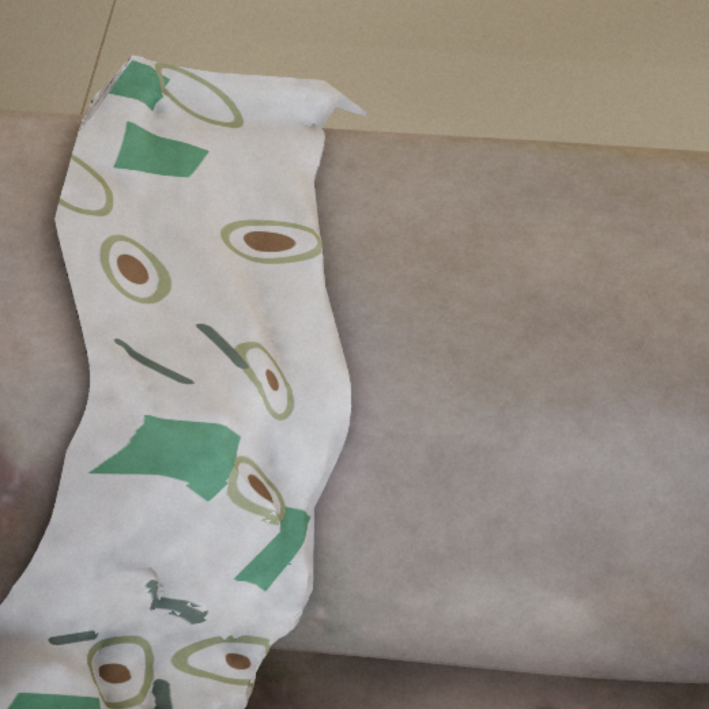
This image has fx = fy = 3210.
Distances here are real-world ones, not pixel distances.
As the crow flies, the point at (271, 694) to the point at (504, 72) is 4.1 feet.
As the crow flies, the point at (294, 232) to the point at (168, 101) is 0.4 feet.
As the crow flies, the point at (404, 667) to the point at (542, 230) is 0.7 feet.
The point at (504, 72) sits 8.6 feet from the camera.
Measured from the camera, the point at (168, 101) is 5.0 feet away.
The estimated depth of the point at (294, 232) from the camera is 4.8 feet.
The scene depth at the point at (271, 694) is 4.7 feet.
